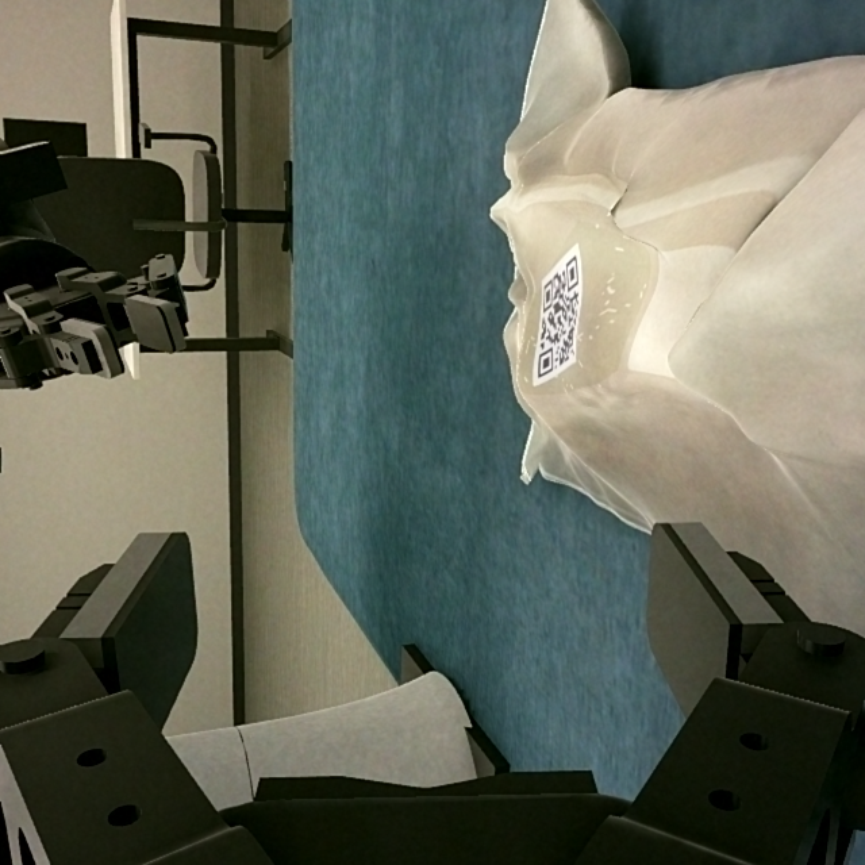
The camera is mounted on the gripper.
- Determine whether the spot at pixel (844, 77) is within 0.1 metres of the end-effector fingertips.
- No.
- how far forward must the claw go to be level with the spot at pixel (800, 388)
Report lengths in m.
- 0.089 metres.
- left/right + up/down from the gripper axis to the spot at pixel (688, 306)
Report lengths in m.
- The alignment correction needed for the spot at pixel (688, 306) in the end effector's frame is 0.075 metres right and 0.026 metres up.
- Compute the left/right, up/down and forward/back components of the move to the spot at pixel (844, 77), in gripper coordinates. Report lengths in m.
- Using the gripper's own axes, the move from the fingertips to the spot at pixel (844, 77) is 0.119 metres right, 0.088 metres up and 0.138 metres forward.
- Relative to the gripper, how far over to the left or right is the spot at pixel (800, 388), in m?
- 0.096 metres right to line up with the spot at pixel (800, 388).
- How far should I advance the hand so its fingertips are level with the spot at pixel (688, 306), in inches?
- Looks like 4.8 inches.
